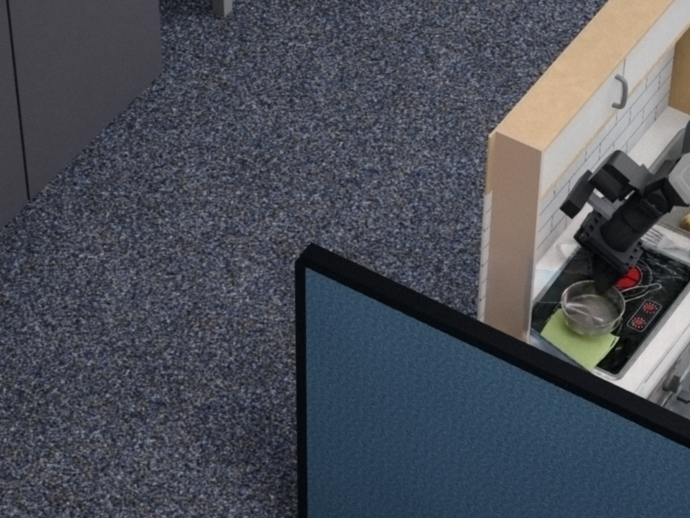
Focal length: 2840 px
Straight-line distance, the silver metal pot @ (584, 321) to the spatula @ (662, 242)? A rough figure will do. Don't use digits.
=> twenty-four centimetres
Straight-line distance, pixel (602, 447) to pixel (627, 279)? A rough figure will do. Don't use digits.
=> forty-two centimetres
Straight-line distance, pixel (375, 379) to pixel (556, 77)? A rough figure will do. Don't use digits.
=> fifty-five centimetres
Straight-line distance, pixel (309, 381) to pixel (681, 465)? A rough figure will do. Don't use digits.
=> sixty-eight centimetres
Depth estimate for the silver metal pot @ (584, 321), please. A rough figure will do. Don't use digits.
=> four hundred thirty-eight centimetres
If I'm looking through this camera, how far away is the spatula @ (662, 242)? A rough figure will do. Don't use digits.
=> four hundred fifty-four centimetres
